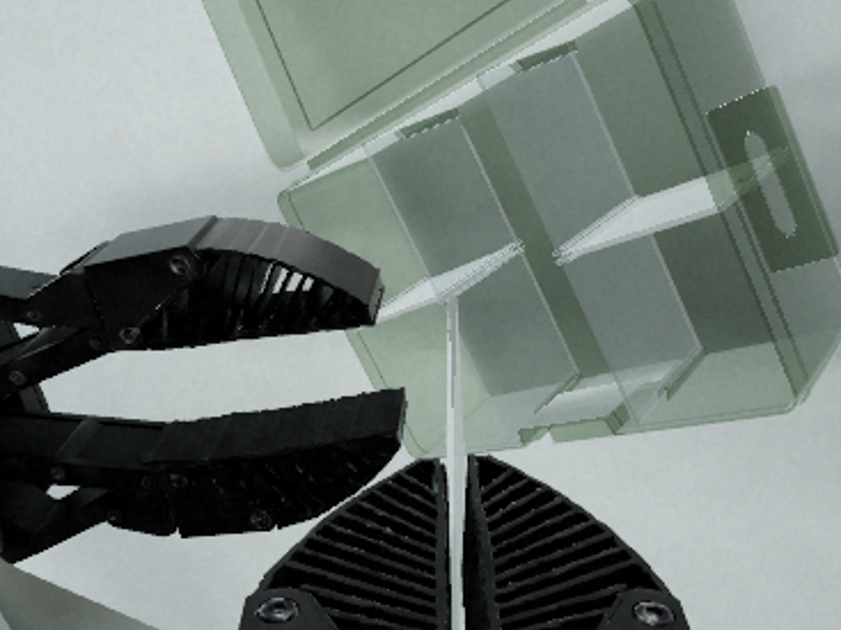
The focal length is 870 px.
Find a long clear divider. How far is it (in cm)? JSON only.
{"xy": [578, 159], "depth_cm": 25.9}
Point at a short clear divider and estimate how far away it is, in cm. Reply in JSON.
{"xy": [672, 200], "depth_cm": 24.6}
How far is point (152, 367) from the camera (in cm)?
55.5
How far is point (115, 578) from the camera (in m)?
0.807
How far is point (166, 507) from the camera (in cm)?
24.9
